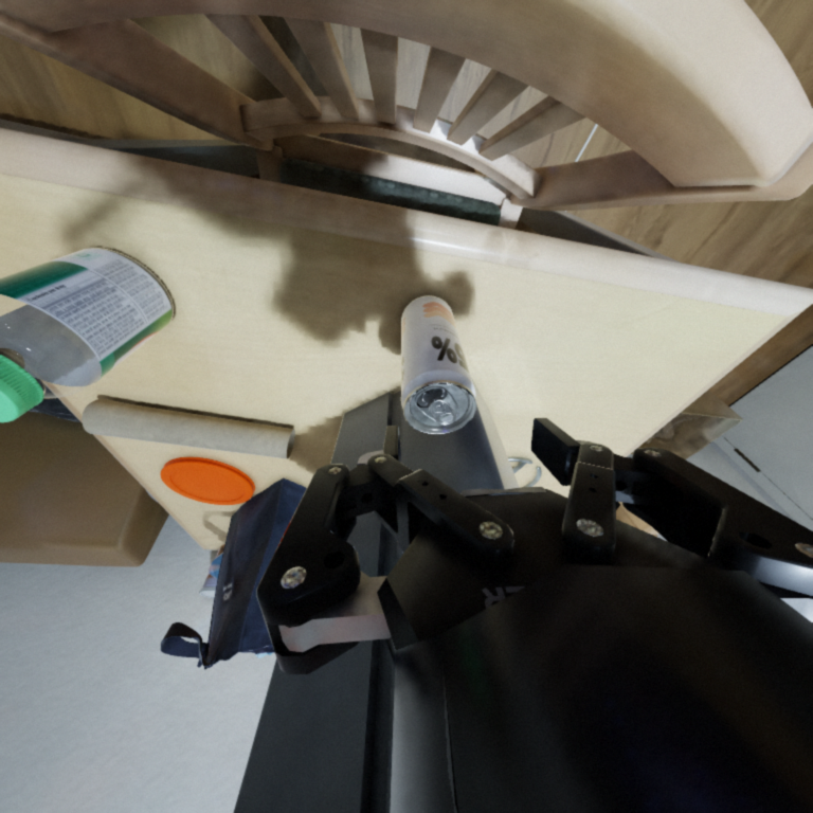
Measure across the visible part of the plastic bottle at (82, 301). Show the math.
Physical size ≈ 12.8 cm
Edges: (11, 359), (135, 260)
Size in pixels = sqrt((135 - 11)^2 + (359 - 260)^2) = 159 px
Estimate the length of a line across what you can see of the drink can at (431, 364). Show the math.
Physical size ≈ 5.3 cm
Edges: (401, 364), (467, 364)
Size in pixels = 467 - 401 = 66 px
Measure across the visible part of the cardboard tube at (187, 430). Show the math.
Physical size ≈ 4.5 cm
Edges: (186, 445), (190, 412)
Size in pixels = sqrt((190 - 186)^2 + (445 - 412)^2) = 33 px
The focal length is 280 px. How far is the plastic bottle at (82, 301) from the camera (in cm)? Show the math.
Distance from the camera = focal length * physical size / size in pixels = 280 * 12.8 / 159 = 22.5 cm
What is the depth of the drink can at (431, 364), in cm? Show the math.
Distance from the camera = focal length * physical size / size in pixels = 280 * 5.3 / 66 = 22.5 cm
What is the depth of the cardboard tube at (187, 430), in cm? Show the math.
Distance from the camera = focal length * physical size / size in pixels = 280 * 4.5 / 33 = 38.2 cm
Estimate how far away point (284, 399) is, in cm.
39.0
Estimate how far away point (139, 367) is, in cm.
34.9
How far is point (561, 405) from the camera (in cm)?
40.5
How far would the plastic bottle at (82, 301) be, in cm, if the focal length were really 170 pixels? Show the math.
Distance from the camera = focal length * physical size / size in pixels = 170 * 12.8 / 159 = 13.7 cm
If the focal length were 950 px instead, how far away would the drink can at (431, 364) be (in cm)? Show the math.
Distance from the camera = focal length * physical size / size in pixels = 950 * 5.3 / 66 = 76.3 cm
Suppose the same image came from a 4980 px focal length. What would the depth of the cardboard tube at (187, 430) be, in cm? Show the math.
Distance from the camera = focal length * physical size / size in pixels = 4980 * 4.5 / 33 = 679.1 cm
